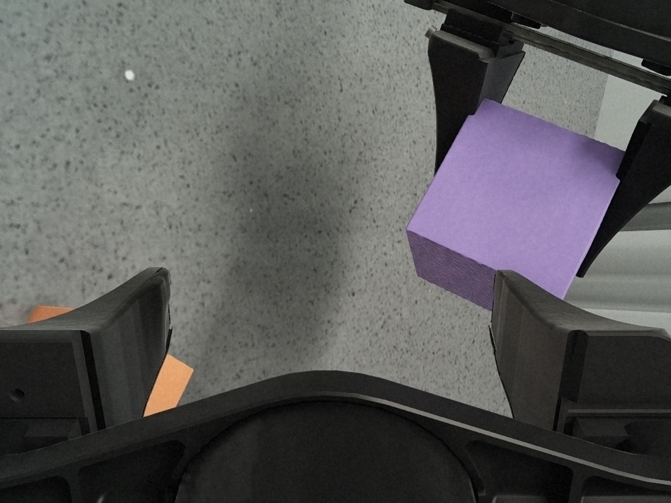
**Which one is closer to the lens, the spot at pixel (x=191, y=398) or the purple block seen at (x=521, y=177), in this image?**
purple block seen at (x=521, y=177)

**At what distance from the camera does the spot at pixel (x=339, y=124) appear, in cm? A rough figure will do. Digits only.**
48

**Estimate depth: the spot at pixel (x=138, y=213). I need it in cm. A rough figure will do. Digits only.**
37

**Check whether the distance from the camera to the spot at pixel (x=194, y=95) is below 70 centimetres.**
yes

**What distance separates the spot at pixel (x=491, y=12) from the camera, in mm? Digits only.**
263

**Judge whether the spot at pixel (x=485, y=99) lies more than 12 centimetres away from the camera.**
yes

